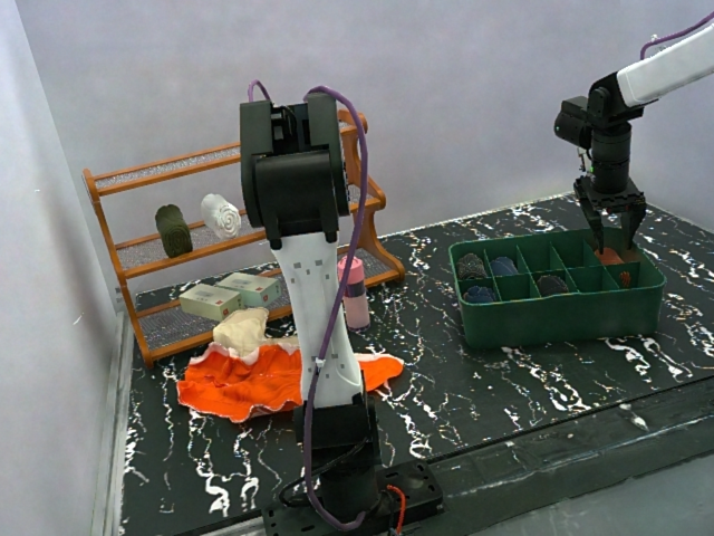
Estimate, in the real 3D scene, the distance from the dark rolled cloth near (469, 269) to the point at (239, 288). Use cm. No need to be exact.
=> 42 centimetres
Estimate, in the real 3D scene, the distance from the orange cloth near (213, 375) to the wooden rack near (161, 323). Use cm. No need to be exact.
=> 20 centimetres
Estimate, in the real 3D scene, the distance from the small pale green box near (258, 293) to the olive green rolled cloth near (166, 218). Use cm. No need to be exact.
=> 21 centimetres
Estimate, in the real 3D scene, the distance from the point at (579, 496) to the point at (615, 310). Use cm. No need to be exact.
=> 33 centimetres
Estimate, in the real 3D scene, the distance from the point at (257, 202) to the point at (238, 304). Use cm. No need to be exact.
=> 63 centimetres
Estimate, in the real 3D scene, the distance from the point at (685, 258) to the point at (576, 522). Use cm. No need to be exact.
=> 68 centimetres
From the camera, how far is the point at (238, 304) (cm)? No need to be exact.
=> 120 centimetres
